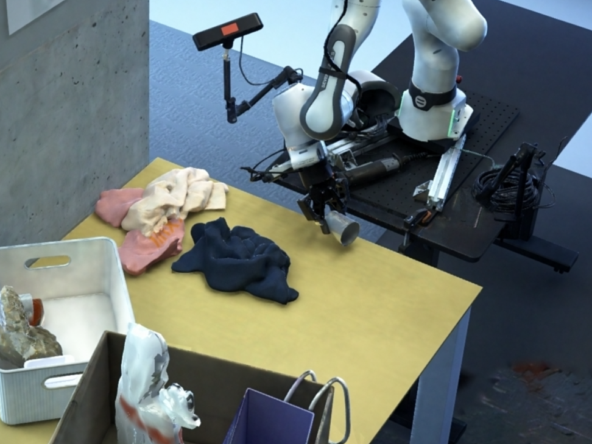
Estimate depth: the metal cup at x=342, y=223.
10.7 feet
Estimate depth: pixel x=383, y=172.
11.6 feet
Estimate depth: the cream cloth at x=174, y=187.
11.2 feet
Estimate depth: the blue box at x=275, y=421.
8.6 feet
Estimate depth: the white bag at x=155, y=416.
8.1 feet
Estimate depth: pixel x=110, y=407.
9.2 feet
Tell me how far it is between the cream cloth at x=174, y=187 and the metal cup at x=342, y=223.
1.4 feet
